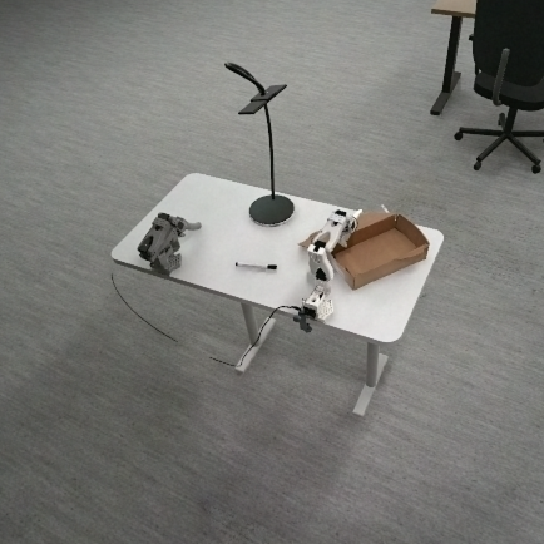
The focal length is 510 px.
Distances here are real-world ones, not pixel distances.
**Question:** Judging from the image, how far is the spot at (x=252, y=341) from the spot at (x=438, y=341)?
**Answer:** 0.89 m.

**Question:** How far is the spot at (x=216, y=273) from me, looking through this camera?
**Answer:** 1.81 m.

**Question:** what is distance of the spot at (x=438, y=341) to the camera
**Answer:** 2.38 m.

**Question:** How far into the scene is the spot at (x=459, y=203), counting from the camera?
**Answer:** 3.06 m.

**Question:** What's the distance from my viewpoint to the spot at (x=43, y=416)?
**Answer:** 2.35 m.

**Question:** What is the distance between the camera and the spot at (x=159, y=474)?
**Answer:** 2.09 m.

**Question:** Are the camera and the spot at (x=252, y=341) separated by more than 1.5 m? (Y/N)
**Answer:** Y.

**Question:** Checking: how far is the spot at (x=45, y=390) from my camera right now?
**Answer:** 2.45 m.

